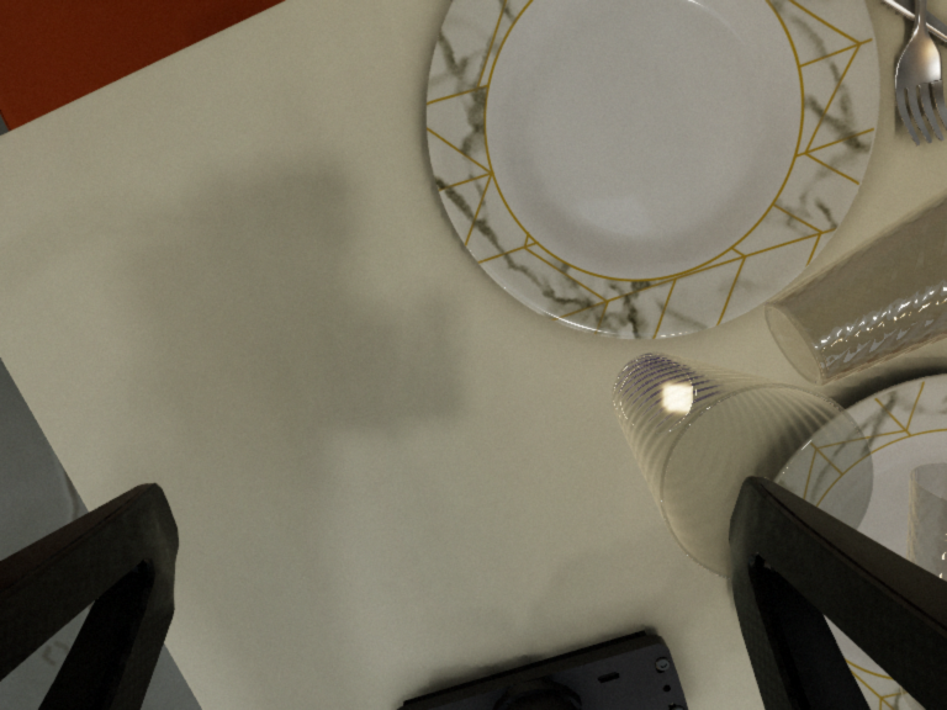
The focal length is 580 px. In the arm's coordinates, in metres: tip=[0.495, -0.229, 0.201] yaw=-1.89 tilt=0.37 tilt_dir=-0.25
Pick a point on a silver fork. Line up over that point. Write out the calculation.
Silver fork: at (927, 64)
Going straight down, the gripper lands at: (472, 320)
Error right in the picture ≈ 0.266 m
Error up in the picture ≈ 0.147 m
Picture right, in the arm's axes = (cos(yaw), sin(yaw)) = (cos(-1.89), sin(-1.89)) = (-0.314, -0.949)
Picture up, in the arm's axes = (-sin(yaw), cos(yaw)) = (0.949, -0.314)
Move = error right × picture right + error up × picture up = 0.266 × (-0.314, -0.949) + 0.147 × (0.949, -0.314) = (0.056, -0.299) m
Goal = tip + move = (0.495, -0.229) + (0.056, -0.299) = (0.551, -0.528) m
Length of the move = √(0.056² + (-0.299)²) = 0.304 m
Lined up already (within 0.02 m)? 0.304 ≥ 0.02, so no
